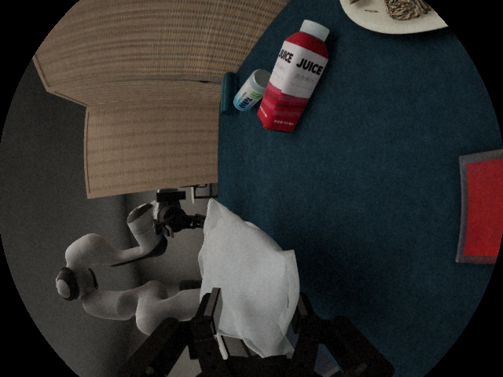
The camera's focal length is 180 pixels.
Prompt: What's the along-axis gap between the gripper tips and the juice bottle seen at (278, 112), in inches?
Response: 5.4 inches forward.

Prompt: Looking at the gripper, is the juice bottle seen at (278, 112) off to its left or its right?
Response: Right.

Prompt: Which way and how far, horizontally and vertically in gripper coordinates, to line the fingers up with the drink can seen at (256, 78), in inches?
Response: Shift 0.3 inches right and 12.0 inches up.

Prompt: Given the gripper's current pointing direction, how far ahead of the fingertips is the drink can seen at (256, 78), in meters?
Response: Around 0.219 meters forward.

